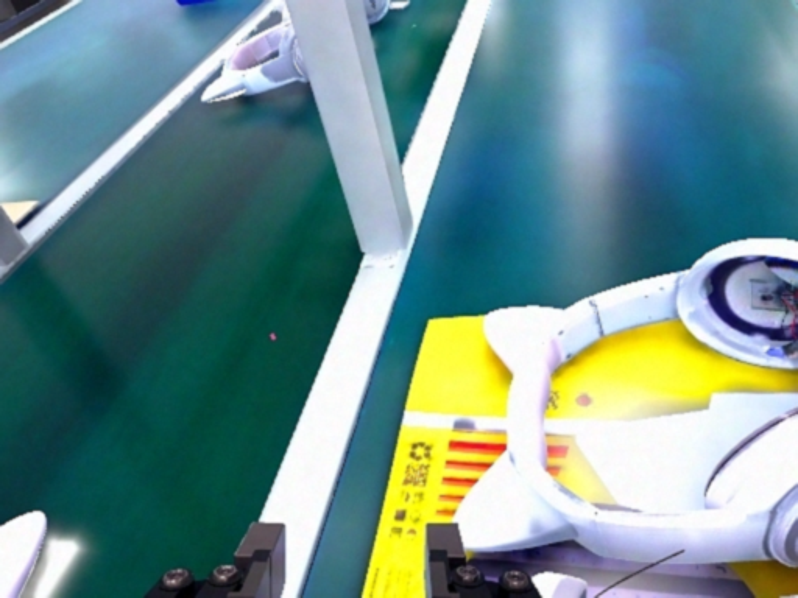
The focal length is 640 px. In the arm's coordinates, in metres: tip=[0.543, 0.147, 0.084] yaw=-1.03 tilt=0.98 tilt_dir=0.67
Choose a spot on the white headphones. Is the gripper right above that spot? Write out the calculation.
White headphones: pixel (747, 505)
Spot straight below the gripper: below the image
Error right in the image ≈ 0.141 m
Error up in the image ≈ 0.067 m
Image right, in the arm's axes = (cos(yaw), sin(yaw)) = (cos(-1.03), sin(-1.03)) = (0.515, -0.857)
Image up, in the arm's axes = (-sin(yaw), cos(yaw)) = (0.857, 0.515)
Move = error right · image right + error up · image up = 0.141 · (0.515, -0.857) + 0.067 · (0.857, 0.515) = (0.130, -0.086) m
Target = tip + move = (0.543, 0.147) + (0.130, -0.086) = (0.673, 0.061) m
Length of the move = √(0.130² + (-0.086)²) = 0.156 m
Lined up (within 0.02 m)? 0.156 ≥ 0.02, so no
